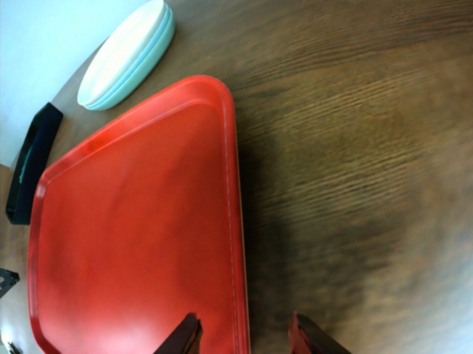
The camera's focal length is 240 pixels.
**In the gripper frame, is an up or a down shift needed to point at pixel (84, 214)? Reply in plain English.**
In gripper coordinates, pointing straight at pixel (84, 214) requires the gripper to move down.

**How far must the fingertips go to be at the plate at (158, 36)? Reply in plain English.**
Distance from the fingertips to the plate at (158, 36): 10.8 in.

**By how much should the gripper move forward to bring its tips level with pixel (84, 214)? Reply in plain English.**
The forward offset of pixel (84, 214) from the gripper's fingertips along the gripper's pointing direction is 5.8 in.

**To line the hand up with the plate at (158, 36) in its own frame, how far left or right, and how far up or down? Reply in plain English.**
To center the plate at (158, 36) on the tool axis, the gripper moves 3.6 in to the left and 6.7 in up.

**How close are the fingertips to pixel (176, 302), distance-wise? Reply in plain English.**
Measured at the fingertips, my distance to pixel (176, 302) is 3.1 in.

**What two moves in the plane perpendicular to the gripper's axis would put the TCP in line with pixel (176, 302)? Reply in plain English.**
The alignment correction needed for pixel (176, 302) in the end effector's frame is 1.7 in to the left and 1.7 in down.

